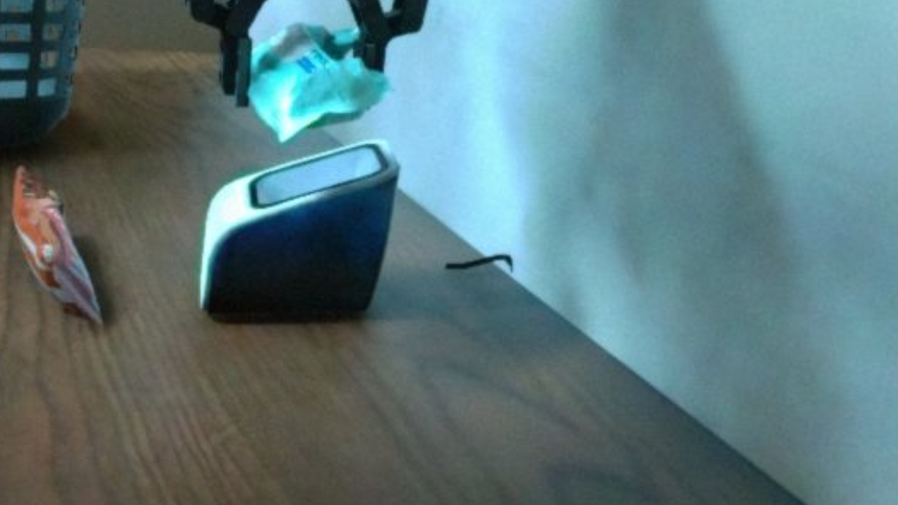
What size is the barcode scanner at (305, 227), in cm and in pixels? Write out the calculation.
Physical size ~ 10.7 cm
Endpoints: (206, 227), (390, 227)
Apparent size = 390 - 206 = 184 px
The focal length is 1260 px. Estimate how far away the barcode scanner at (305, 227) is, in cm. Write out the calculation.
Depth = focal length * physical size / apparent size = 1260 * 10.7 / 184 = 73.3 cm
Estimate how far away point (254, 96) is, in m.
0.658
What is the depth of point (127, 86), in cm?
126.8
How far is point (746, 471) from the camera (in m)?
0.610
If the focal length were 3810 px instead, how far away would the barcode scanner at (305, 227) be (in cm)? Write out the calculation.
Depth = focal length * physical size / apparent size = 3810 * 10.7 / 184 = 221.6 cm
